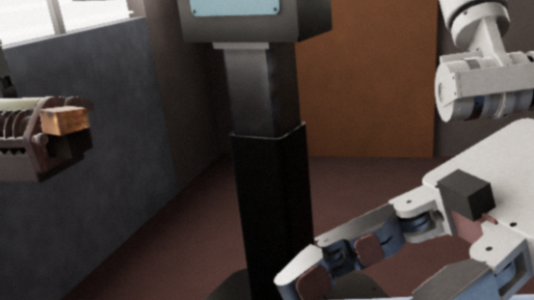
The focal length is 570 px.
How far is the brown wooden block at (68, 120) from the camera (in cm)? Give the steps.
Real span ≈ 5.5 cm
Edges: (41, 123), (88, 118)
Apparent span = √((88 − 41)² + (123 − 118)²) = 47 px
Distance = focal length × real span / apparent span = 570 × 5.5 / 47 = 66.7 cm
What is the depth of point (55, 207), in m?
2.146
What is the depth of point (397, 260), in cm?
228.8
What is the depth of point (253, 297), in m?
1.508
